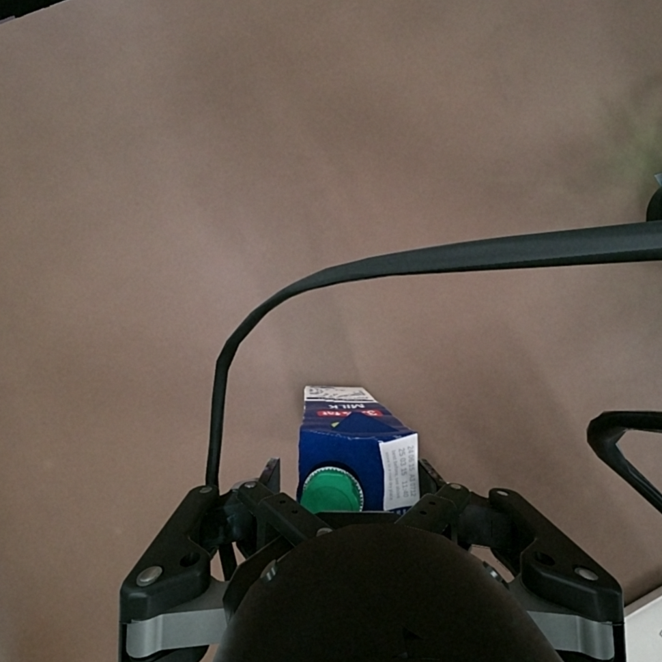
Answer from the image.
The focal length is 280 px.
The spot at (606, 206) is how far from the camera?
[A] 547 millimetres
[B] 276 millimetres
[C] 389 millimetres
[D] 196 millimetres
C
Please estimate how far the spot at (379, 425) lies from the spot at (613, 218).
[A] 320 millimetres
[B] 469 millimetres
B
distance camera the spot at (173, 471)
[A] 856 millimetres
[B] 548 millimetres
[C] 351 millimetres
C
